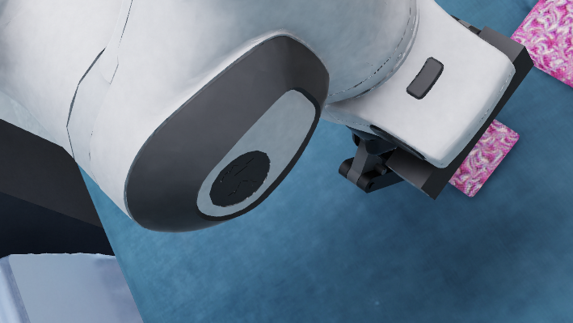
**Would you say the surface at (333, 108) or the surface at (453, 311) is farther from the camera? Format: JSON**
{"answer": "surface at (453, 311)"}

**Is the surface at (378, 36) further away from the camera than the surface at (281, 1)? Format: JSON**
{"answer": true}

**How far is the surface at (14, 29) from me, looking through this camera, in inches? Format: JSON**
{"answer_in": 15.5}

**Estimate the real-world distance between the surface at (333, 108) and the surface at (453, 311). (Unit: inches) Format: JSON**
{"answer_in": 8.9}

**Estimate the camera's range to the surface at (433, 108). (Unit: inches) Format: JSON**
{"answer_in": 16.4}

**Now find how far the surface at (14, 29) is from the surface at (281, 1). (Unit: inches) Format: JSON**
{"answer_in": 5.5}

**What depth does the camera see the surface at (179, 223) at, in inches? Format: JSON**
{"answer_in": 14.7}

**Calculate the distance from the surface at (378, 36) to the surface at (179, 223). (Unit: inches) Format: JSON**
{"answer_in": 5.1}

